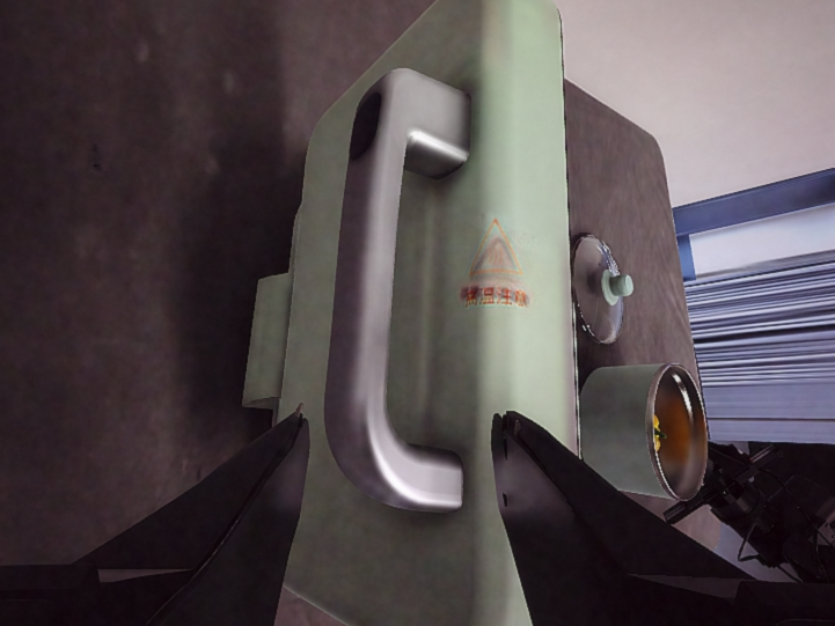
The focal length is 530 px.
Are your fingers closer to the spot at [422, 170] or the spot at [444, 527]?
spot at [444, 527]
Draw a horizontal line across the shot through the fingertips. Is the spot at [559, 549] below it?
yes
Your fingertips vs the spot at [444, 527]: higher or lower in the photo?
higher
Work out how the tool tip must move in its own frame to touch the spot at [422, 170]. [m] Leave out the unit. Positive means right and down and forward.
(0.008, -0.051, 0.089)
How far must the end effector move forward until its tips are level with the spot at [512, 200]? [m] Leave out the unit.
0.069
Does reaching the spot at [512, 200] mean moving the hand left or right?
right
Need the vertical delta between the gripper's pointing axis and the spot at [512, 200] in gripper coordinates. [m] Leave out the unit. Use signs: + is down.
-0.043
